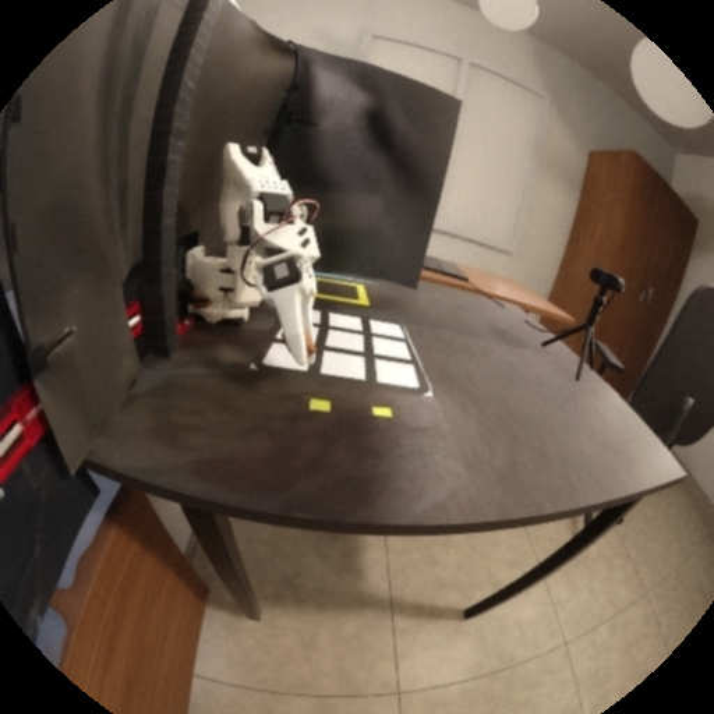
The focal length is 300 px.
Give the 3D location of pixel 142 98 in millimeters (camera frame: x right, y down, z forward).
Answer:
(-253, -306, 189)

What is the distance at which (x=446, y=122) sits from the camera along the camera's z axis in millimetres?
482

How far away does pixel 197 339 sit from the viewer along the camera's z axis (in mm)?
325

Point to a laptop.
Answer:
(435, 269)

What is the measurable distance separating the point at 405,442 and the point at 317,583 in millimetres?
746

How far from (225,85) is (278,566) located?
1.169m

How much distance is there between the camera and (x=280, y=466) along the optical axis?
202 mm

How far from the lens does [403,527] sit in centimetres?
17.9

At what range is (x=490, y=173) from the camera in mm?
1533

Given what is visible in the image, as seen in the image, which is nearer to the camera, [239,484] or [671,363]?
[239,484]

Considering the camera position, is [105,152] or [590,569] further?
[590,569]

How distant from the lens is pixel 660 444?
304 mm

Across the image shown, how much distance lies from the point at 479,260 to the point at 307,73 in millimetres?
1689

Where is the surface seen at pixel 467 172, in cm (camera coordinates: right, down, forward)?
(69.8, -116.4, 153.8)

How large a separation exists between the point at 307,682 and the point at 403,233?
1126mm

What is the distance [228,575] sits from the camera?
1.043ft

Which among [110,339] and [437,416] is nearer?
[110,339]

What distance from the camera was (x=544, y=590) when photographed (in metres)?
0.681
